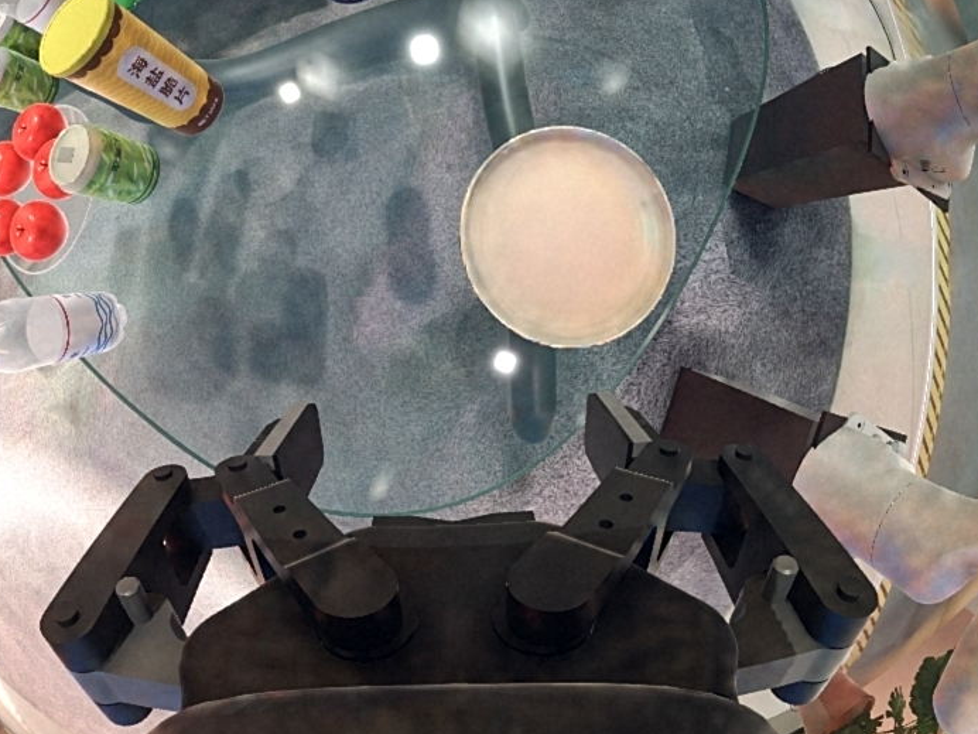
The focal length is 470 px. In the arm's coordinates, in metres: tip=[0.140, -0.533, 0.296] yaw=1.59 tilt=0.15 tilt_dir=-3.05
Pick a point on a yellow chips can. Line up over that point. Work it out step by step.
Yellow chips can: pixel (96, 62)
Going straight down, the gripper lands at: (455, 330)
Offset right in the image ~ -0.241 m
Offset up in the image ~ 0.219 m
Image right, in the arm's axes = (cos(yaw), sin(yaw)) = (cos(1.59), sin(1.59)) = (-0.019, 1.000)
Image up, in the arm's axes = (-sin(yaw), cos(yaw)) = (-1.000, -0.019)
Move = offset right * image right + offset up * image up = -0.241 * (-0.019, 1.000) + 0.219 * (-1.000, -0.019) = (-0.214, -0.245) m
Goal = tip + move = (0.140, -0.533) + (-0.214, -0.245) = (-0.074, -0.778) m
Distance to move = sqrt((-0.214)**2 + (-0.245)**2) = 0.325 m
Lined up to begin with (within 0.02 m)? 0.325 >= 0.02, so no
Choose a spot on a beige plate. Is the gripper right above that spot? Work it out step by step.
Beige plate: pixel (604, 258)
Going straight down, the gripper lands at: (455, 330)
Offset right in the image ~ 0.137 m
Offset up in the image ~ 0.062 m
Image right, in the arm's axes = (cos(yaw), sin(yaw)) = (cos(1.59), sin(1.59)) = (-0.019, 1.000)
Image up, in the arm's axes = (-sin(yaw), cos(yaw)) = (-1.000, -0.019)
Move = offset right * image right + offset up * image up = 0.137 * (-0.019, 1.000) + 0.062 * (-1.000, -0.019) = (-0.065, 0.136) m
Goal = tip + move = (0.140, -0.533) + (-0.065, 0.136) = (0.075, -0.397) m
Distance to move = sqrt((-0.065)**2 + 0.136**2) = 0.151 m
Lined up (within 0.02 m)? 0.151 >= 0.02, so no
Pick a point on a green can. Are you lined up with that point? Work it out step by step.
Green can: pixel (113, 178)
Going straight down, the gripper lands at: (455, 330)
Offset right in the image ~ -0.305 m
Offset up in the image ~ 0.161 m
Image right, in the arm's axes = (cos(yaw), sin(yaw)) = (cos(1.59), sin(1.59)) = (-0.019, 1.000)
Image up, in the arm's axes = (-sin(yaw), cos(yaw)) = (-1.000, -0.019)
Move = offset right * image right + offset up * image up = -0.305 * (-0.019, 1.000) + 0.161 * (-1.000, -0.019) = (-0.155, -0.308) m
Goal = tip + move = (0.140, -0.533) + (-0.155, -0.308) = (-0.015, -0.841) m
Distance to move = sqrt((-0.155)**2 + (-0.308)**2) = 0.345 m
Lined up (within 0.02 m)? 0.345 >= 0.02, so no
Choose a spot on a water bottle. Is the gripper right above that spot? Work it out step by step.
Water bottle: pixel (24, 344)
Going straight down, the gripper lands at: (455, 330)
Offset right in the image ~ -0.348 m
Offset up in the image ~ 0.022 m (measured parallel to the ground, though from here the point appears below the landing spot)
Image right, in the arm's axes = (cos(yaw), sin(yaw)) = (cos(1.59), sin(1.59)) = (-0.019, 1.000)
Image up, in the arm's axes = (-sin(yaw), cos(yaw)) = (-1.000, -0.019)
Move = offset right * image right + offset up * image up = -0.348 * (-0.019, 1.000) + 0.022 * (-1.000, -0.019) = (-0.015, -0.348) m
Goal = tip + move = (0.140, -0.533) + (-0.015, -0.348) = (0.125, -0.881) m
Distance to move = sqrt((-0.015)**2 + (-0.348)**2) = 0.348 m
Lined up (within 0.02 m)? 0.348 >= 0.02, so no
